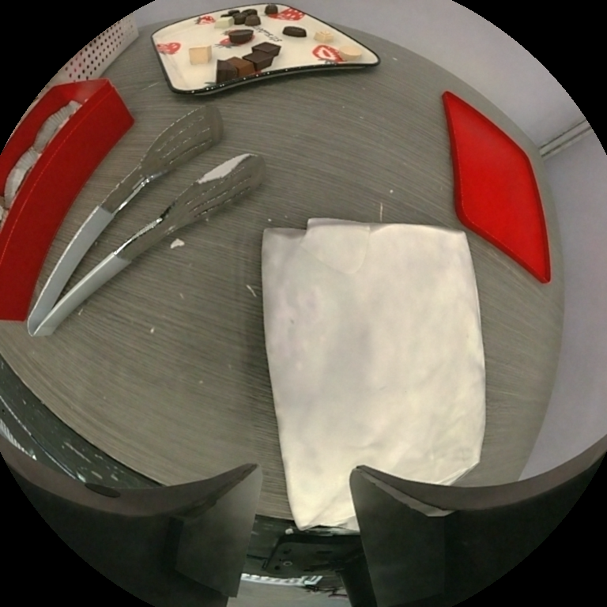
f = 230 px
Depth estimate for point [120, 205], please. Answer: 128 mm
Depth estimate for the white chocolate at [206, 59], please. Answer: 148 mm
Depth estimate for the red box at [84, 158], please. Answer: 115 mm
